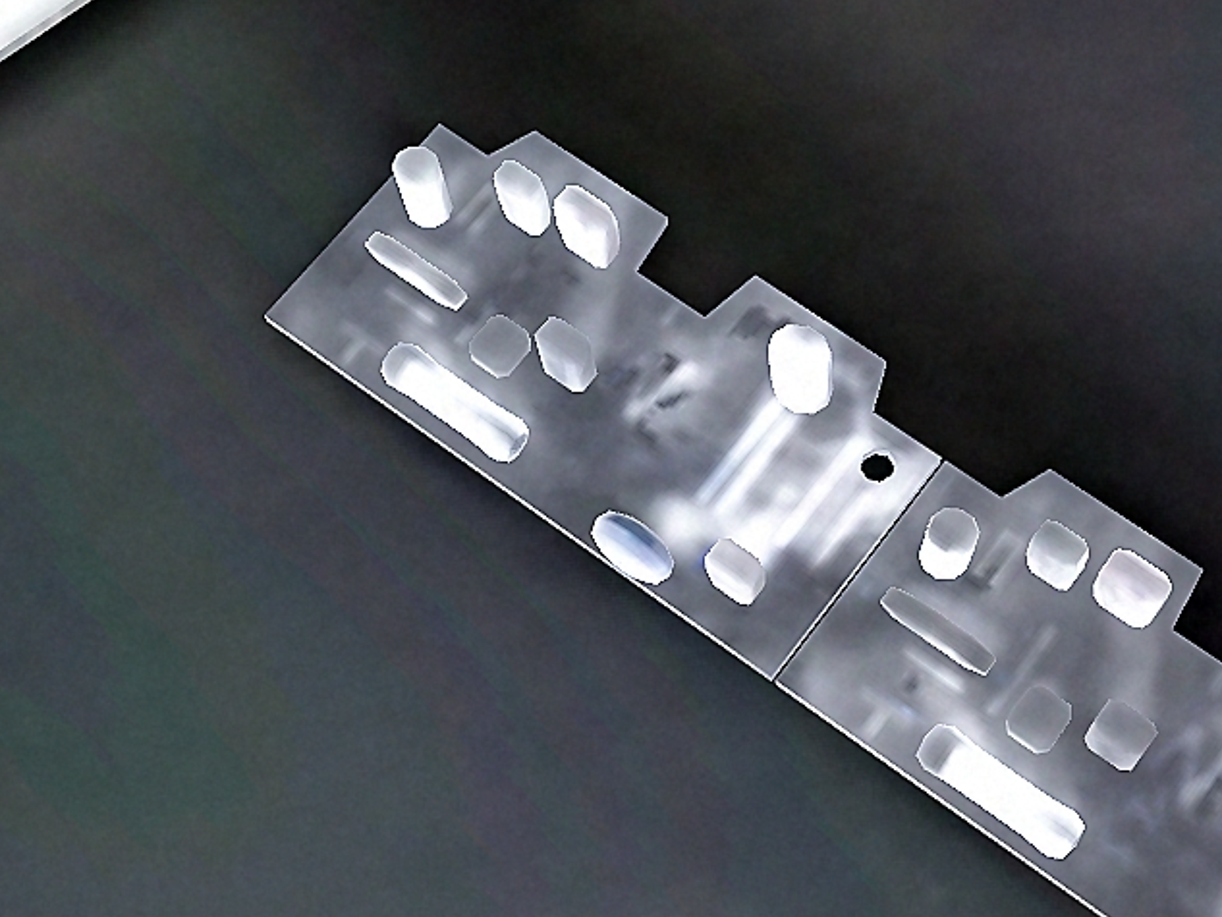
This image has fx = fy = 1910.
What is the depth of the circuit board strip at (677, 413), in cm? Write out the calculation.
Physical size ≈ 7.7 cm
Edge pixels: (372, 195), (871, 552)
Apparent size = √((871 - 372)² + (552 - 195)²) = 614 px
Distance = focal length × physical size / apparent size = 1910 × 7.7 / 614 = 24.0 cm
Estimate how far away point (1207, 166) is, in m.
0.237
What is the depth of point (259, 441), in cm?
22.9
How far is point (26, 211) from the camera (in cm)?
24.0
